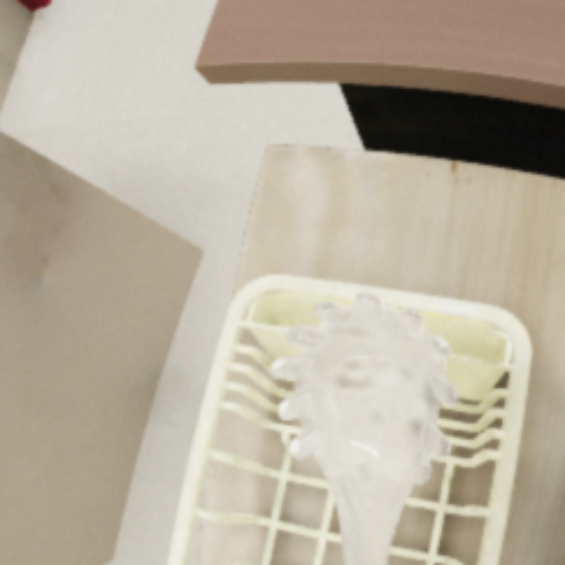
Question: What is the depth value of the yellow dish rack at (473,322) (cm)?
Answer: The distance from the camera to the yellow dish rack at (473,322) is 20.8 centimeters.

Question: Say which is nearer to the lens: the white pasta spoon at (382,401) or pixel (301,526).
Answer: Of the two, the white pasta spoon at (382,401) and pixel (301,526), the one nearest the camera is the white pasta spoon at (382,401).

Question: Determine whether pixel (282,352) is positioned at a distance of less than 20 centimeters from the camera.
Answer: nope

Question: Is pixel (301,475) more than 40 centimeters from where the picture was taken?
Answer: nope

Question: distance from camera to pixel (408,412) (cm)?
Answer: Pixel (408,412) sits 11.3 centimeters from the camera.

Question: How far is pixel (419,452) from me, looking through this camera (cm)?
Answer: Pixel (419,452) sits 10.8 centimeters from the camera.

